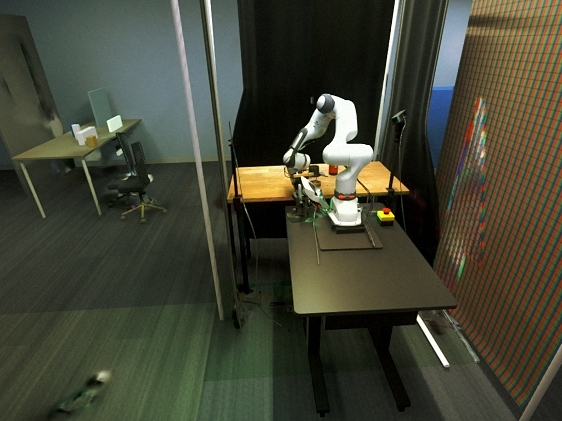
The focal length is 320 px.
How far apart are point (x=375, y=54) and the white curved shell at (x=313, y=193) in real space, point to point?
about 146 centimetres
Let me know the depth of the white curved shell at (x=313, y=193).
about 175 centimetres
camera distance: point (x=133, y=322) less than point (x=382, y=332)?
no
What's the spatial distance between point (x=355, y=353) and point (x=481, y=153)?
about 141 centimetres
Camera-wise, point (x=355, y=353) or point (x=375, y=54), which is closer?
point (x=355, y=353)
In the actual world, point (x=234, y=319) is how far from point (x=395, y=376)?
about 111 centimetres
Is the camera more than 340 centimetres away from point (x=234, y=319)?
no
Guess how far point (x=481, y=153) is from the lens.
about 178 centimetres
